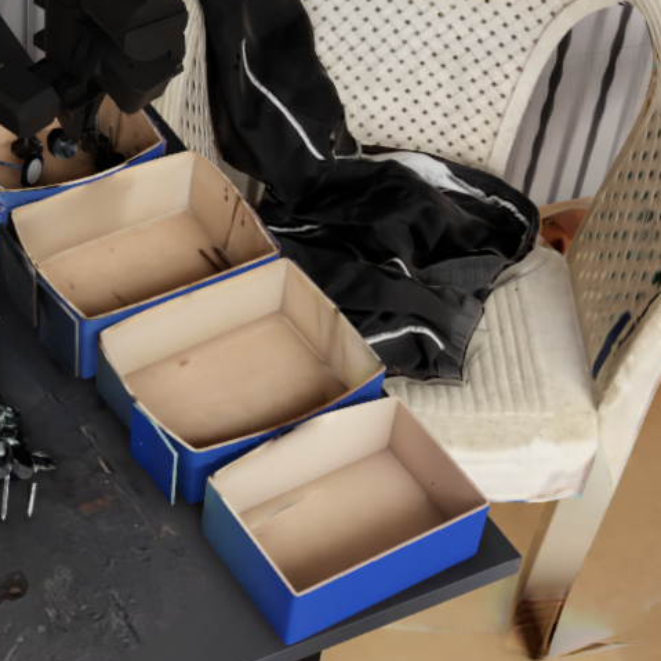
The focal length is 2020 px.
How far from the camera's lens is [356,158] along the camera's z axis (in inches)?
87.66

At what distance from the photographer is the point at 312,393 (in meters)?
1.594

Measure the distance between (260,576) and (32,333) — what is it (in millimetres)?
313

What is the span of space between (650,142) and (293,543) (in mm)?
831

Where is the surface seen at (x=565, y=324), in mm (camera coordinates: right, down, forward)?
(257, -6, 2216)

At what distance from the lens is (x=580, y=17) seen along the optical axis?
2.209 m

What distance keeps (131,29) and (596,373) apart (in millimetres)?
829

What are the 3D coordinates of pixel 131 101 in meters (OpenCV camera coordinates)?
(-0.154, -0.177, 1.561)

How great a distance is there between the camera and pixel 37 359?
159.0cm

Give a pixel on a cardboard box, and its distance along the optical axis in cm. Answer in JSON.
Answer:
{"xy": [188, 405], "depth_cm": 157.1}

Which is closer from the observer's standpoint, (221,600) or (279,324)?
(221,600)

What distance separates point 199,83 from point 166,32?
1.978 ft

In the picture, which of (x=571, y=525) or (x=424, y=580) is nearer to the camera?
(x=424, y=580)

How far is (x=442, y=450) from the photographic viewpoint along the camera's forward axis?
1494 mm

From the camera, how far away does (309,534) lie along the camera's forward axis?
1.498 meters

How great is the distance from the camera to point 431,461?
4.967 ft

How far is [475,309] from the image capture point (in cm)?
215.3

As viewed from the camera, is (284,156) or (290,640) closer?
(290,640)

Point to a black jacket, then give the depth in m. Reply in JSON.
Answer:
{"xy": [446, 244], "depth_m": 2.207}
